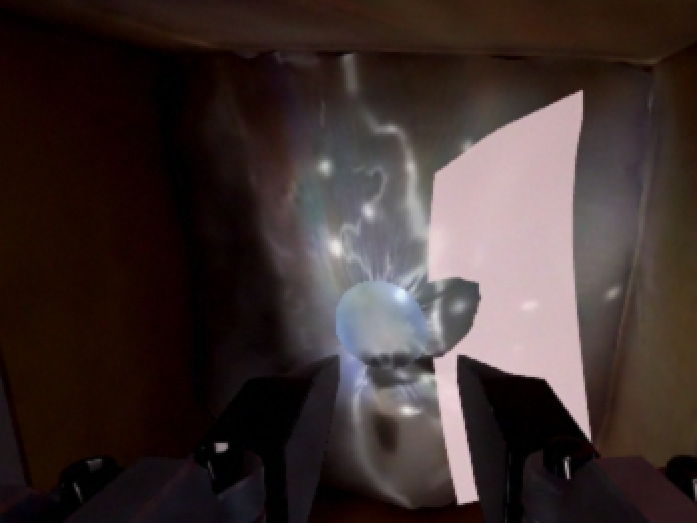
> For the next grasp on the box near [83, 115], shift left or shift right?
left
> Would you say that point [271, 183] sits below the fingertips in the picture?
no
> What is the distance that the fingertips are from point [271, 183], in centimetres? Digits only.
29.6
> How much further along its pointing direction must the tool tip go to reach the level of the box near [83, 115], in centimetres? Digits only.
23.1
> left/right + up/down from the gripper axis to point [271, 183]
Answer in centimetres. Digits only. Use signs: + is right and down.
-9.8, -4.4
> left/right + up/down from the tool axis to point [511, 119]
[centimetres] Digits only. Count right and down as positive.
7.5, -8.6
